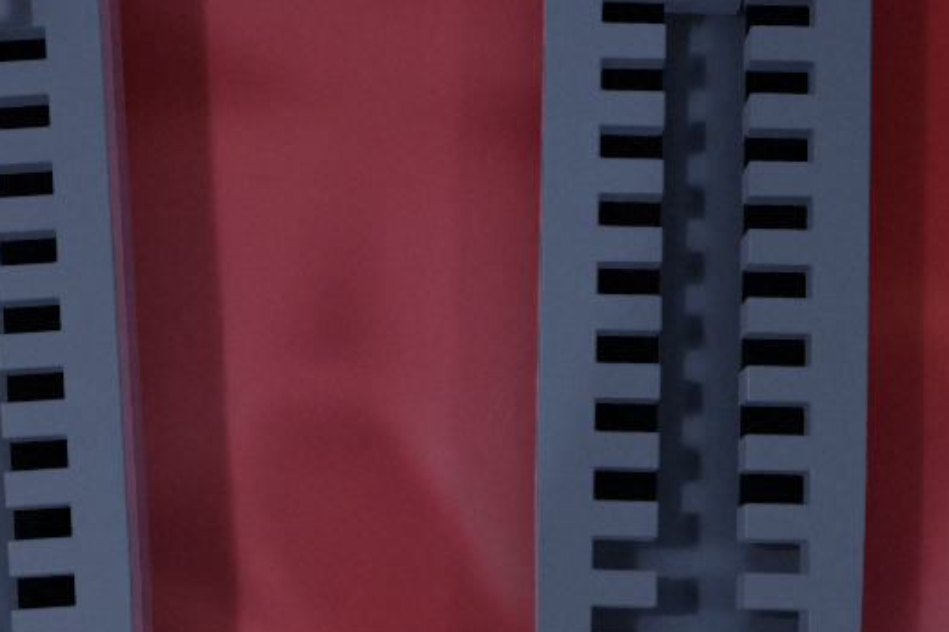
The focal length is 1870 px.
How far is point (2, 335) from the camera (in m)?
0.133
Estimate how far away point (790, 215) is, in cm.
13.6
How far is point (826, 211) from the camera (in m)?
0.133
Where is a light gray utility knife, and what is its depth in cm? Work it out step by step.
Pixel: (706, 148)
Edge pixels: (533, 477), (867, 481)
Size in pixels = √((867 − 533)² + (481 − 477)²) = 334 px
True size ≈ 2.4 cm
Depth = focal length × true size / size in pixels = 1870 × 2.4 / 334 = 13.4 cm
